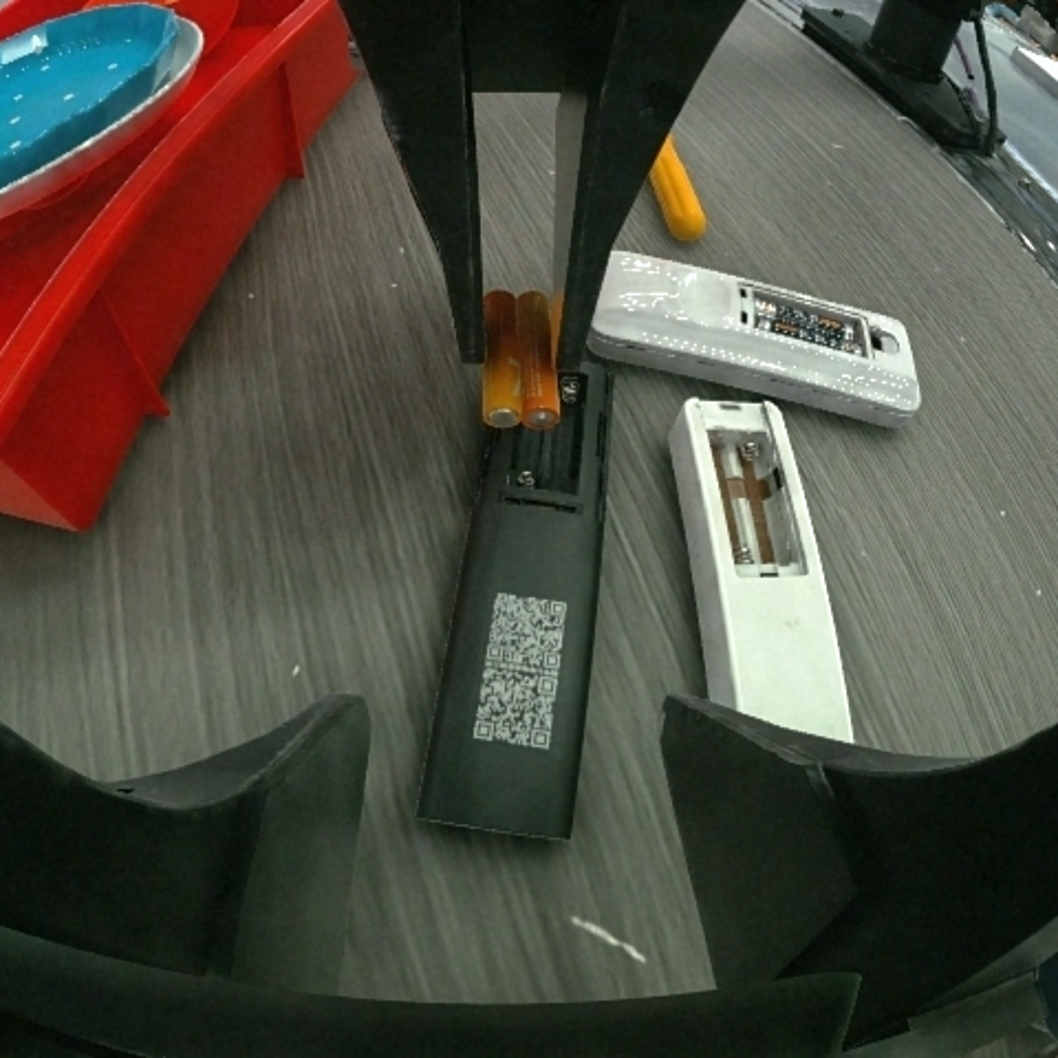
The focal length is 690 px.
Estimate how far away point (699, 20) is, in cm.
9.2
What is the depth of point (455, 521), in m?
0.211
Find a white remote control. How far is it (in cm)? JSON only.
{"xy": [657, 294], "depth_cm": 22.8}
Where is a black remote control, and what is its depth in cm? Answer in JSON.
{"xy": [510, 580], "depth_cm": 18.6}
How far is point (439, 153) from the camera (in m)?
0.127
